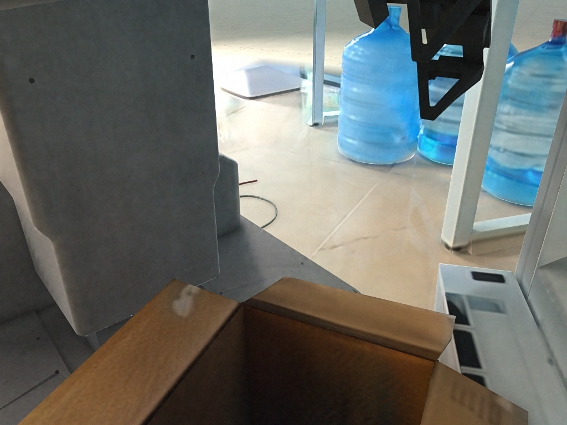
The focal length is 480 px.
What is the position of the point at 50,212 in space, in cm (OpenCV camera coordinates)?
(-19.4, 0.0, 40.1)

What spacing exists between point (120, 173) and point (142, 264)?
102 millimetres

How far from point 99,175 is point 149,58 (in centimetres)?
10.9

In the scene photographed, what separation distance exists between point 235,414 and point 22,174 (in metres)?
0.27

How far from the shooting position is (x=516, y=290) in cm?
48.1

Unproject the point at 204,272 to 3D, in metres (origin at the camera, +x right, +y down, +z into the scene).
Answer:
(-0.088, 0.067, 0.539)

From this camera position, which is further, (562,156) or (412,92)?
(412,92)

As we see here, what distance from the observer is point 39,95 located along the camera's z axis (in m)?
0.36

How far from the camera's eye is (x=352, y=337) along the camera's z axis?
1.219 ft

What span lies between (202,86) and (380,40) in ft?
3.71

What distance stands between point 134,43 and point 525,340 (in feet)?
1.37

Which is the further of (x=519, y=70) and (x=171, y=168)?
(x=519, y=70)

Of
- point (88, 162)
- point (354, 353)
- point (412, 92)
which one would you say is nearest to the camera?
point (354, 353)

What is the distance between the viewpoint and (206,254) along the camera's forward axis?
53.1 cm

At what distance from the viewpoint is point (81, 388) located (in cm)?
32.2

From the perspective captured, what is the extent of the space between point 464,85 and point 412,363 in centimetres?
28.7

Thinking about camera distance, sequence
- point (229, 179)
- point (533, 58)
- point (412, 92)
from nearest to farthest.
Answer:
point (229, 179)
point (533, 58)
point (412, 92)

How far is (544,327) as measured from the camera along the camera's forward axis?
1.418 ft

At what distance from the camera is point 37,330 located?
572 mm

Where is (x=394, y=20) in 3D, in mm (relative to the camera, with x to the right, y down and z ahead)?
(335, -579, 1454)

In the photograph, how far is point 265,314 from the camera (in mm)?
399

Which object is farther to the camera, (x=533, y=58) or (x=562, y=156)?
(x=533, y=58)

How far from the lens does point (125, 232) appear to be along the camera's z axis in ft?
1.49
